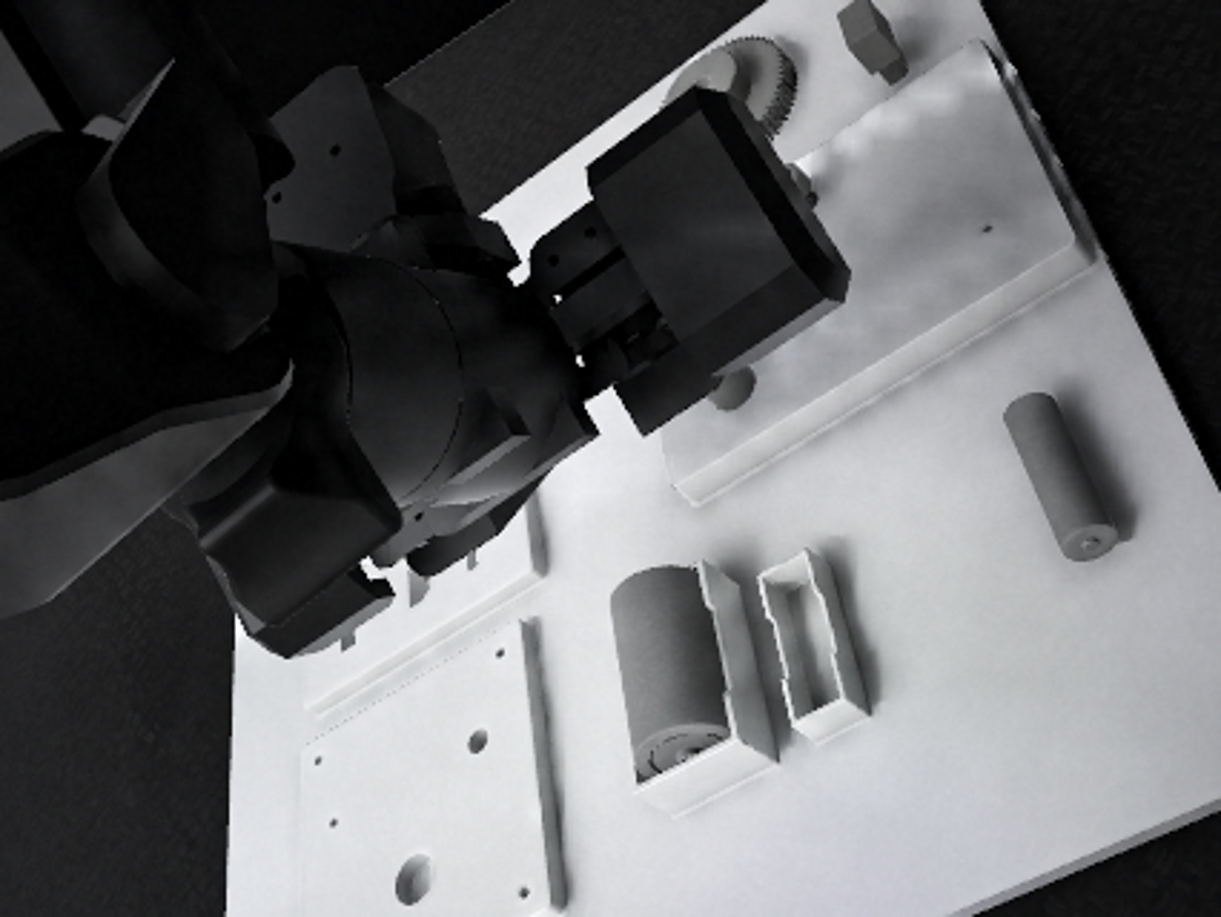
Input: Tell me if the thin gray rod at [1081, 540] would slide into a 3 centimeters opening without touching the sides. Answer yes or no.
Output: yes
Input: Would the thick gray cylinder at [652, 603] go between two walls 4 centimeters apart? Answer yes or no.
Output: yes
Input: Depth-wise, which is further back, the thick gray cylinder at [652, 603] or the gray rectangular block at [875, 58]?
Output: the gray rectangular block
